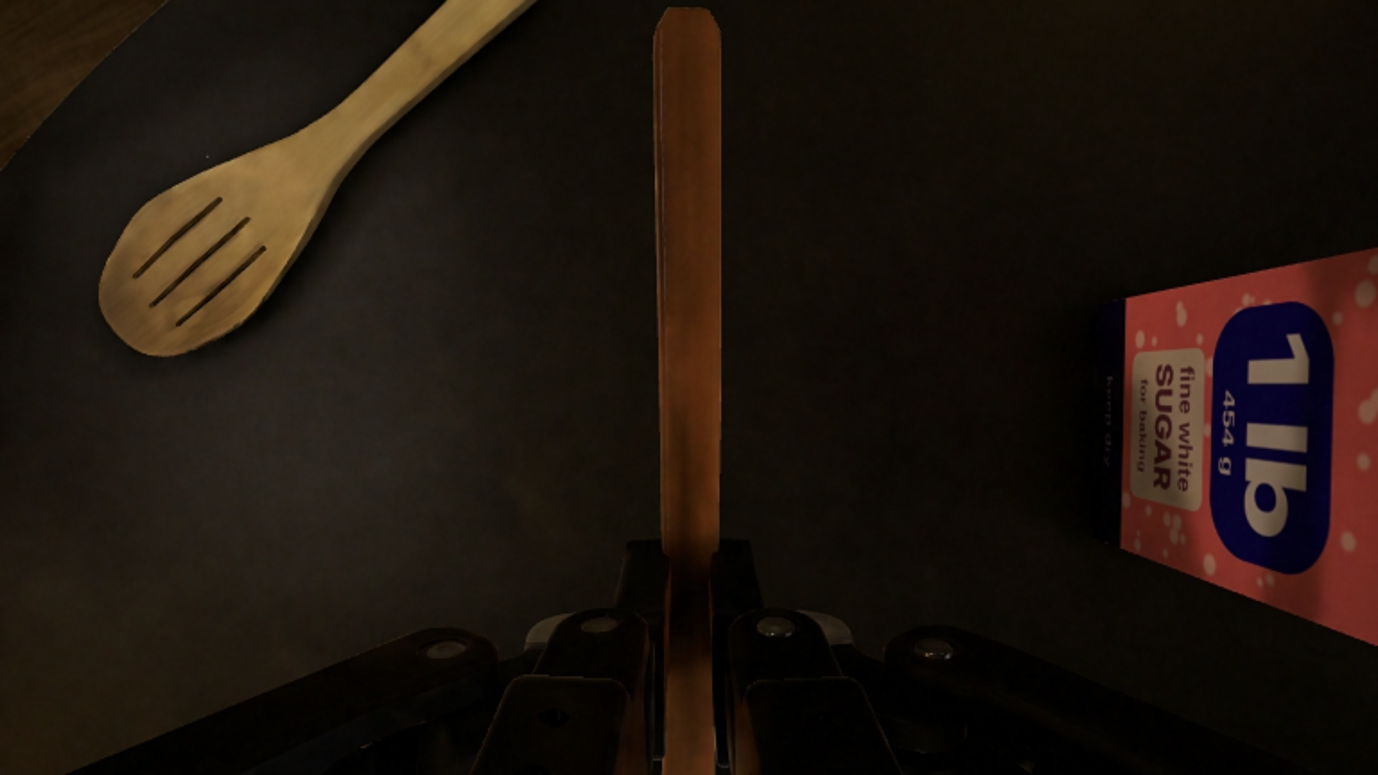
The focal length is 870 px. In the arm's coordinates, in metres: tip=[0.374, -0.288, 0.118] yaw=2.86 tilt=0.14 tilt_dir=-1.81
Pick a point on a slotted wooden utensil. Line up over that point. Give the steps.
Slotted wooden utensil: at (286, 169)
Spot straight below the gripper: (691, 472)
Gap right in the picture: about -0.160 m
Gap up in the picture: about 0.122 m
Picture right, in the arm's axes = (cos(yaw), sin(yaw)) = (cos(2.86), sin(2.86)) = (-0.961, 0.278)
Picture up, in the arm's axes = (-sin(yaw), cos(yaw)) = (-0.278, -0.961)
Move = gap right * picture right + gap up * picture up = -0.160 * (-0.961, 0.278) + 0.122 * (-0.278, -0.961) = (0.120, -0.162) m
Target = tip + move = (0.374, -0.288) + (0.120, -0.162) = (0.494, -0.450) m
Length of the move = sqrt(0.120^2 + (-0.162)^2) = 0.202 m
Lined up to begin with (within 0.02 m)? 0.202 >= 0.02, so no
